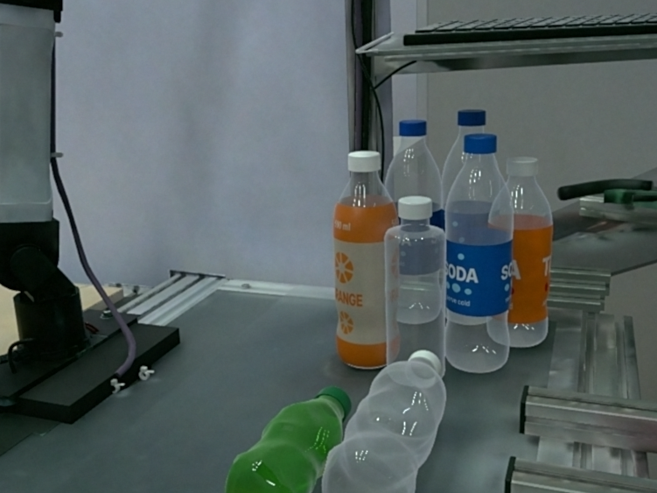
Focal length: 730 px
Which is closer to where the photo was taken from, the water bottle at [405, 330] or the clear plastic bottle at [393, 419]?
The clear plastic bottle is nearer the lens.
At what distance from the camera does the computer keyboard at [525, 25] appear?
26.6 inches.
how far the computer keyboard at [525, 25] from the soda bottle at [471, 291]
Close to 10.0 inches.
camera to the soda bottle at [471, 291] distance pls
Roughly 26.6 inches.
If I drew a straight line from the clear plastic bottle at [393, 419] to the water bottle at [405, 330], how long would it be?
About 6.4 inches.
